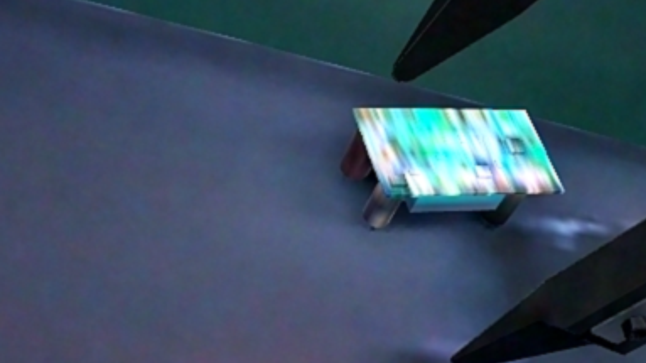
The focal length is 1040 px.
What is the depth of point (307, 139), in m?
0.335
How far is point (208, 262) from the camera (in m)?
0.299
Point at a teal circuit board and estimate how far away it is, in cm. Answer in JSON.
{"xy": [473, 147], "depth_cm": 31.7}
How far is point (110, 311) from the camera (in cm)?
28.1
